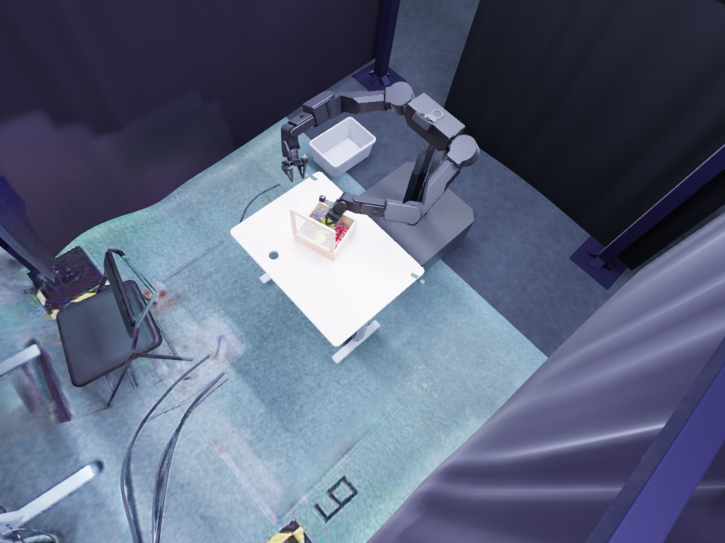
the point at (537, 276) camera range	3.09 metres
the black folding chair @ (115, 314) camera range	2.28 metres
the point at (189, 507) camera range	2.30 metres
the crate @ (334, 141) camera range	3.36 metres
